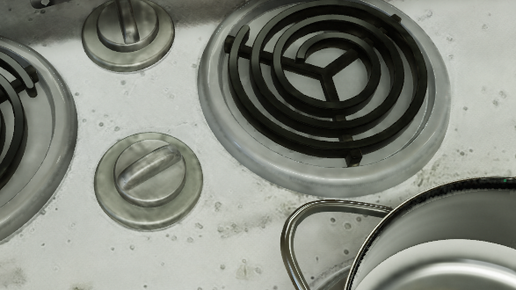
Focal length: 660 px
By my estimate, the stove knob near [152, 164] is 31.0 cm from the camera.
A gripper closing on the stove knob near [152, 164] needs an opening of about 3.5 cm.
